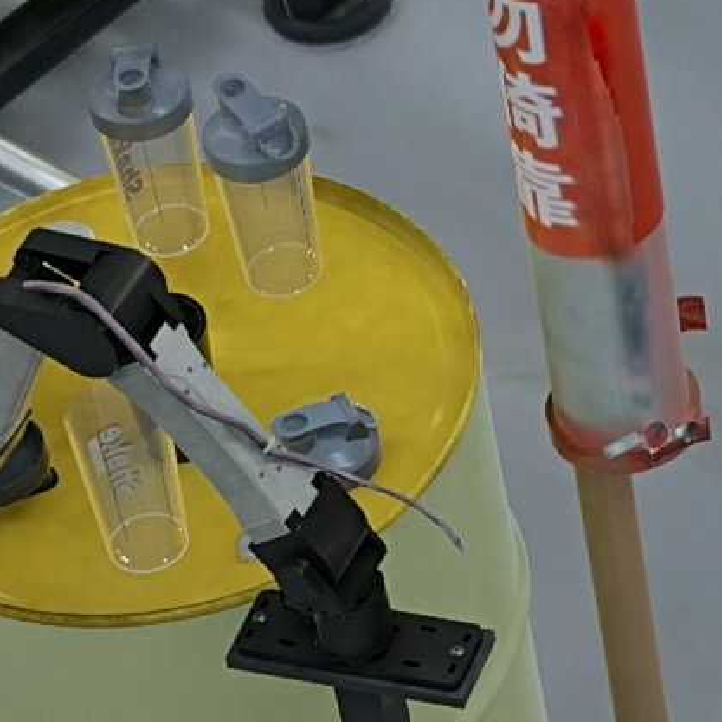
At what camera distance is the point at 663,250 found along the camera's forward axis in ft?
14.554

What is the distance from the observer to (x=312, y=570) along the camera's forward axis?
4.178 metres

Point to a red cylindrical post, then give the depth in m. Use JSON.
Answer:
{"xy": [544, 44], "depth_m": 4.233}

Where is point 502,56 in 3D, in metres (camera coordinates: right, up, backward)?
(0.117, 0.250, -4.275)

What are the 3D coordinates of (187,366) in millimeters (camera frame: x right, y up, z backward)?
(-138, -4, -4131)

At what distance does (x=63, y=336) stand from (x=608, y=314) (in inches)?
21.99

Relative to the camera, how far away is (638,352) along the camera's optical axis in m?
4.470

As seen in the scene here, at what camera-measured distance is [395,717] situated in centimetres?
432.5

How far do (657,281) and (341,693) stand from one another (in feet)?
1.500

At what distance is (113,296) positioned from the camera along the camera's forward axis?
409.5 cm

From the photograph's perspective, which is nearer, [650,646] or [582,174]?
[582,174]

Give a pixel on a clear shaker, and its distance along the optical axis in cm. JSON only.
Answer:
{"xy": [127, 477], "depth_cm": 430.4}

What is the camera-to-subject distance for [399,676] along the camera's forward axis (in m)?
4.234

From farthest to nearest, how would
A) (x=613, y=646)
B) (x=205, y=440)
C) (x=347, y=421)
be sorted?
(x=613, y=646) → (x=347, y=421) → (x=205, y=440)

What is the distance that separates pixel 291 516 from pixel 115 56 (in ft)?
1.993

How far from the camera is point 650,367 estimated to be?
14.724 ft

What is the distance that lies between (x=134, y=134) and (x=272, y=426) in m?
0.322

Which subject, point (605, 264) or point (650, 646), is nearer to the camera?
point (605, 264)

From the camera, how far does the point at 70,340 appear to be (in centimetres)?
409.6
